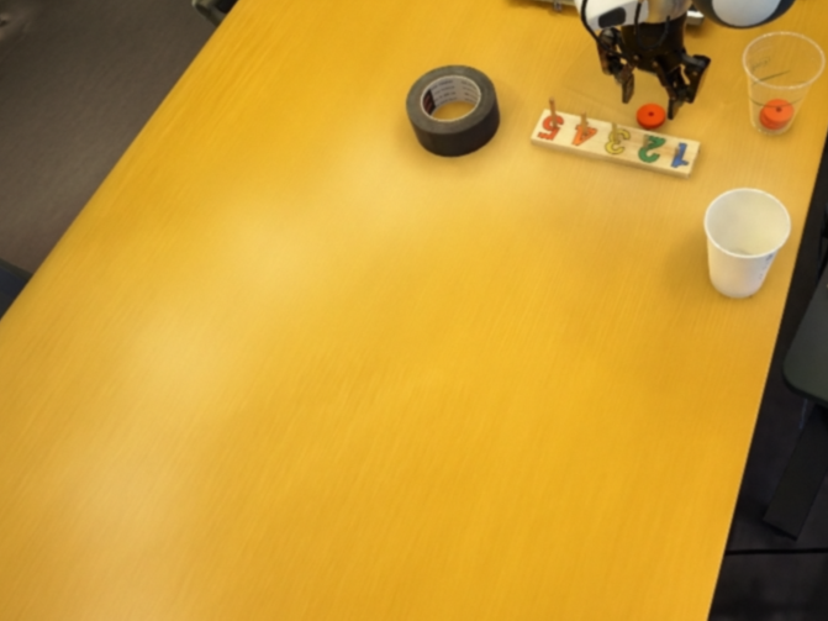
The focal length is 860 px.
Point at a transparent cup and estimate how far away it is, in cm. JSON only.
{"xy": [779, 94], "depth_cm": 100.9}
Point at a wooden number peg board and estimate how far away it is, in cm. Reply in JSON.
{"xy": [562, 130], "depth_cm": 112.1}
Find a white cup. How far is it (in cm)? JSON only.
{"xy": [745, 221], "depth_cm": 96.1}
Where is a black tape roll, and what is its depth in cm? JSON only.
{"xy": [431, 95], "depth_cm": 115.1}
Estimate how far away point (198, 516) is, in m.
0.905
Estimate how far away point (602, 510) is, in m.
0.865
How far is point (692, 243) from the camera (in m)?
1.021
